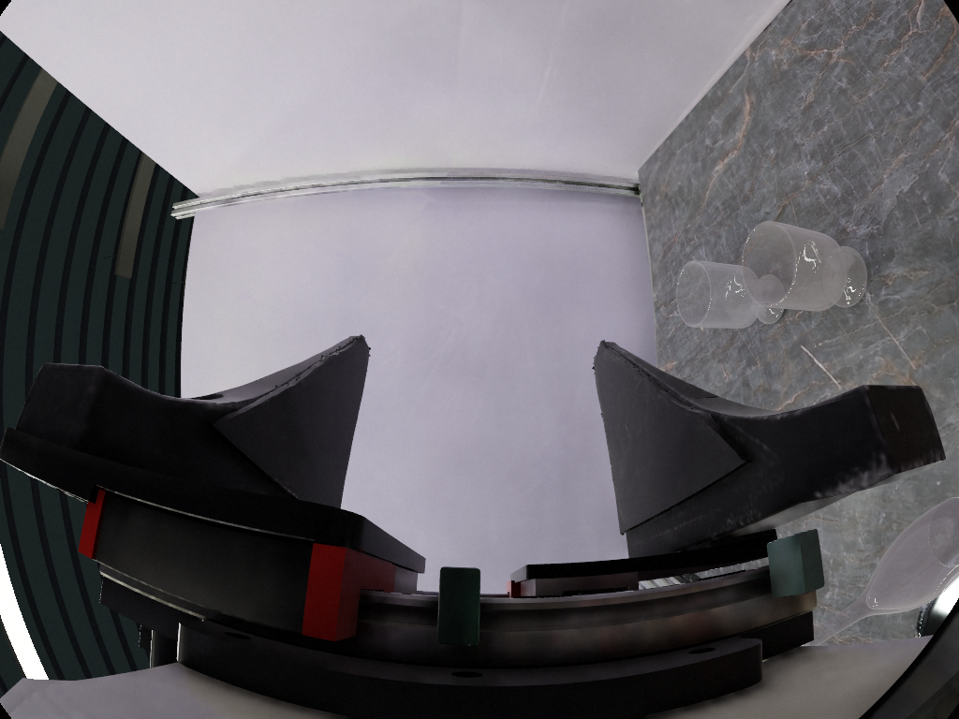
Compute the depth of the clear wine glass @ (789, 276) in camera coordinates. Answer in inches.
Answer:
Approx. 11.4 inches
How far do I need to slide sideways to line up with the clear wine glass @ (789, 276), in inches?
Answer:
10.9 inches to the right
Determine whether the spot at (776, 154) or the spot at (833, 231) is closer to the gripper's fingertip.
Answer:
The spot at (833, 231)
Say how far the tool tip is from the spot at (797, 181). Answer in inches.
Answer:
Approx. 16.1 inches
